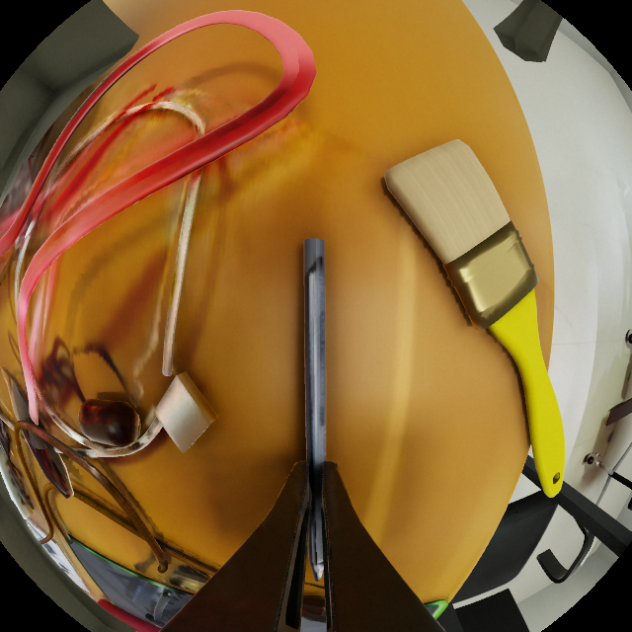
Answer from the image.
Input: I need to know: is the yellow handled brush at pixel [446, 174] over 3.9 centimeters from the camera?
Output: yes
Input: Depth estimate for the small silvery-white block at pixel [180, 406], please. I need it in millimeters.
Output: 85 millimeters
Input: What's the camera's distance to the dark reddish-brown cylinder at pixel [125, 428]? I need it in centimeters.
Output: 8 centimeters
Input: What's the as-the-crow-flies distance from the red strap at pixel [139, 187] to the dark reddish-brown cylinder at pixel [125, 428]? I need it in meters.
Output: 0.09 meters
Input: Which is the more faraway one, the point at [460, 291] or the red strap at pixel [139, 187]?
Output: the point at [460, 291]
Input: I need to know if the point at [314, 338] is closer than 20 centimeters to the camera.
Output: yes
